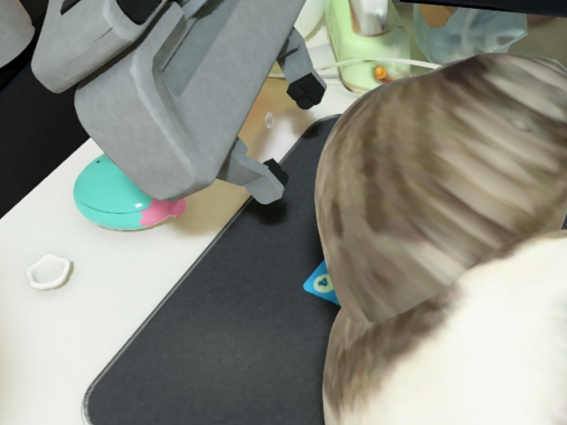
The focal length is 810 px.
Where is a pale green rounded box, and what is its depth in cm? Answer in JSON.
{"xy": [354, 1], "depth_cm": 61.9}
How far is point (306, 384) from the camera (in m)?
0.437
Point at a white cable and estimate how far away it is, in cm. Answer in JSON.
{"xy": [426, 64], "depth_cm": 58.4}
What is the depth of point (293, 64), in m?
0.512
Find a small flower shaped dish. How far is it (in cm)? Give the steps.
Location: (52, 270)
Edges: (30, 284), (68, 258)
Span in pixels = sqrt((68 - 30)**2 + (284 - 258)**2) = 46 px
Real span ~ 2.9 cm
Distance = focal length * real span / span in pixels = 810 * 2.9 / 46 = 51.1 cm
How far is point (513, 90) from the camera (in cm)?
31.8
